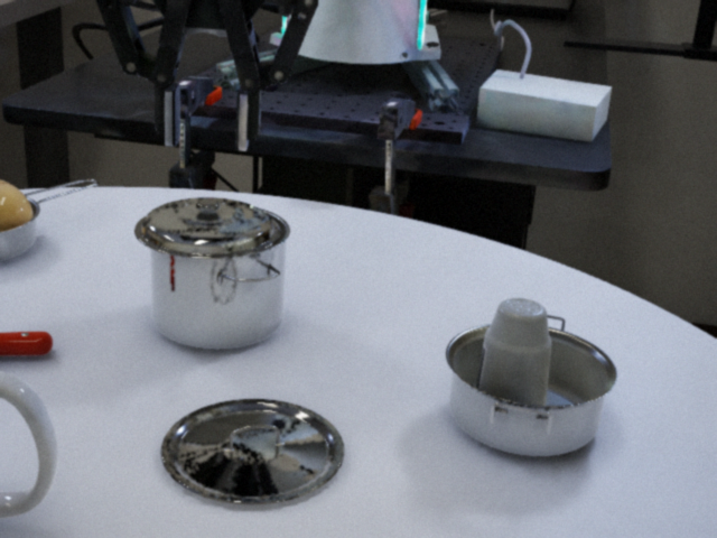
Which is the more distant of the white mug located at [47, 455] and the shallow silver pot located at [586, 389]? shallow silver pot
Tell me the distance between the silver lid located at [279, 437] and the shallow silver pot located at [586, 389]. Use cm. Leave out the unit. 19
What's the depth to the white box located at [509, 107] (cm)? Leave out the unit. 102
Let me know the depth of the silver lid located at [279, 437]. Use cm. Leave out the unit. 57
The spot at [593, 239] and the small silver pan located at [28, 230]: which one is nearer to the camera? small silver pan located at [28, 230]
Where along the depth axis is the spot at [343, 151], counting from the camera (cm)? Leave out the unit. 97
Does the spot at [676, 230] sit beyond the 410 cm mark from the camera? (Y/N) N
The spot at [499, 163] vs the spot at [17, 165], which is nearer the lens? spot at [499, 163]
